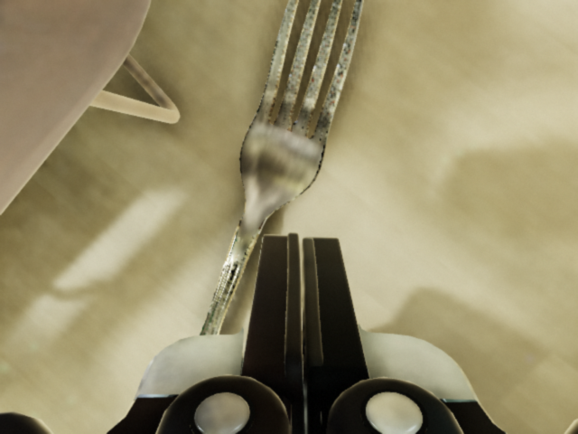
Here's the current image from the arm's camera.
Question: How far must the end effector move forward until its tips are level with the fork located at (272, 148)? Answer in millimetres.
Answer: roughly 65 mm

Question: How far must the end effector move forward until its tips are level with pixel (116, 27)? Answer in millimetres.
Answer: roughly 15 mm

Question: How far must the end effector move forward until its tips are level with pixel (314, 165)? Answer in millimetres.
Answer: roughly 61 mm

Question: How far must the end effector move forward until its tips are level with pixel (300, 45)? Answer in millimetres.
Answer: roughly 61 mm

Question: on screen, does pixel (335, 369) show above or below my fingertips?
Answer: below

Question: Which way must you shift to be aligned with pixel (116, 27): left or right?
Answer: left

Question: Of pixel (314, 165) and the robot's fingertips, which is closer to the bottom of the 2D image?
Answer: the robot's fingertips

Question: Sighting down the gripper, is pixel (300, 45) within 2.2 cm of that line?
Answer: no

